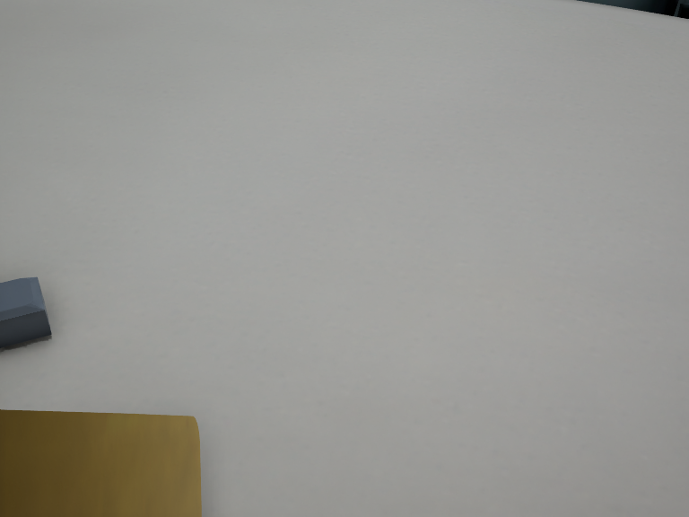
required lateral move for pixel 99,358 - left
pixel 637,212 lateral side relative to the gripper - right
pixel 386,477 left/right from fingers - 7 mm left
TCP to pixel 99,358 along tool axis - 44 mm
